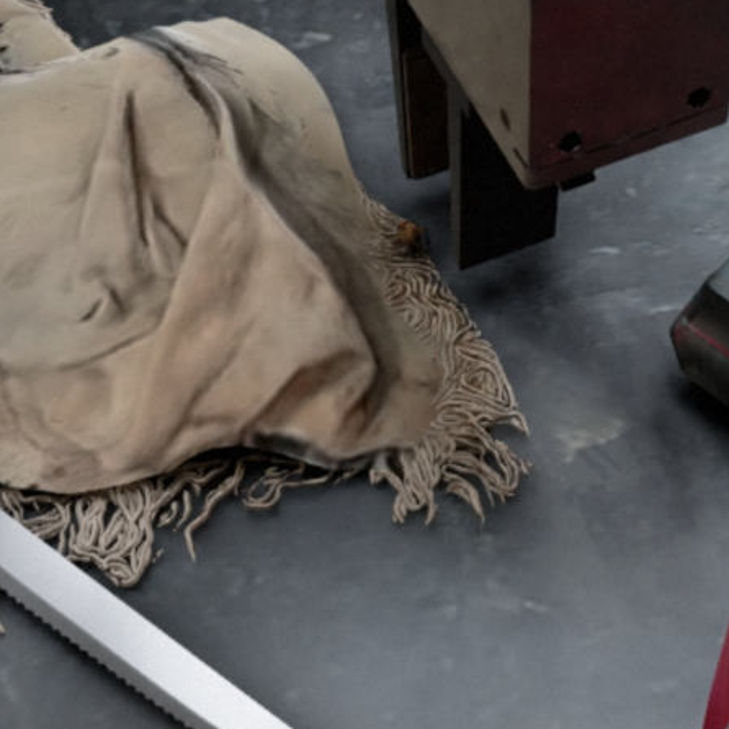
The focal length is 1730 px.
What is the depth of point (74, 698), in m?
0.368
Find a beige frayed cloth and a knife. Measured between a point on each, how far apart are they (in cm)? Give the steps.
Beige frayed cloth: pixel (125, 245), depth ≈ 41.0 cm
Knife: pixel (31, 564), depth ≈ 38.0 cm
Gap across the image ≈ 7.1 cm
Depth gap = 41.0 - 38.0 = 3.0 cm
Distance = sqrt(gap across the image^2 + depth gap^2) = sqrt(7.1^2 + 3.0^2) = 7.7 cm
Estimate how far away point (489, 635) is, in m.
0.376
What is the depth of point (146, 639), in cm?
36.9
